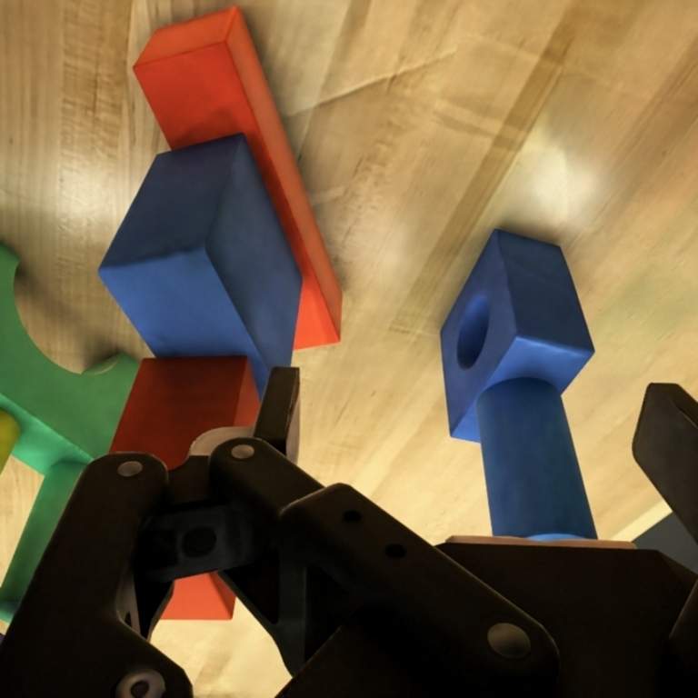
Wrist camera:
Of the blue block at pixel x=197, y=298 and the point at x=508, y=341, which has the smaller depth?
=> the blue block at pixel x=197, y=298
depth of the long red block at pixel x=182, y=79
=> 0.228 m
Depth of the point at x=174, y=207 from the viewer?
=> 0.211 m
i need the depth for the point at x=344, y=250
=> 0.325 m
